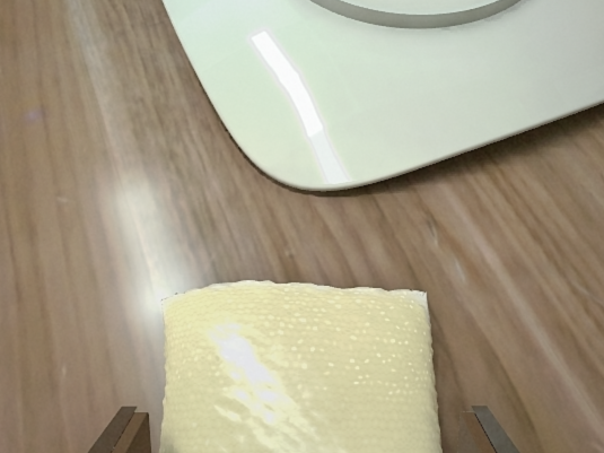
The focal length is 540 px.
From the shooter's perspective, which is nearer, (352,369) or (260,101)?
(352,369)

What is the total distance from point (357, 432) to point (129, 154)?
131 millimetres

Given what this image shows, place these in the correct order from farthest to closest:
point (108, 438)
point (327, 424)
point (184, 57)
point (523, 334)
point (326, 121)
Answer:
point (184, 57) > point (326, 121) > point (523, 334) > point (327, 424) > point (108, 438)

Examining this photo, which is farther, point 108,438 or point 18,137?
point 18,137

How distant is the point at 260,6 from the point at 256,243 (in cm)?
9.7

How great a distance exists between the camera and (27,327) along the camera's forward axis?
173 millimetres

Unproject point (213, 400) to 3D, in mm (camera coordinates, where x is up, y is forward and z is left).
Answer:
(-46, 143, 23)

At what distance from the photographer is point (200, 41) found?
21.5 cm

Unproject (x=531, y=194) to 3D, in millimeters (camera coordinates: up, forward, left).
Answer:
(11, 195, -82)

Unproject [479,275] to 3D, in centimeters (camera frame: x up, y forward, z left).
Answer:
(-1.6, 18.0, -5.9)

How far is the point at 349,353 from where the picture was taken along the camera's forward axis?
14.8 cm

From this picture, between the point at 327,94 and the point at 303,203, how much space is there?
0.136 ft

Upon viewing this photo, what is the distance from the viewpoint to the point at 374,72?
200 millimetres

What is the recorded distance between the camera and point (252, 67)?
20.7 cm

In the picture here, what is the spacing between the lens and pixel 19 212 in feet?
0.634

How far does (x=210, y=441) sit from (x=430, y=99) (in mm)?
135

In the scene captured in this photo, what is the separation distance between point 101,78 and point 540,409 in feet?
0.660

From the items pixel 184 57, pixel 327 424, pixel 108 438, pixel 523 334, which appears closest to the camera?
pixel 108 438

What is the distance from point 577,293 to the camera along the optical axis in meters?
0.176

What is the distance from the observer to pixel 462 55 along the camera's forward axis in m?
0.201

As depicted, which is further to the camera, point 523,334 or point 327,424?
point 523,334

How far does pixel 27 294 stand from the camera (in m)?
0.178

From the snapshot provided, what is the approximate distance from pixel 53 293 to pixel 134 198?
0.042 meters
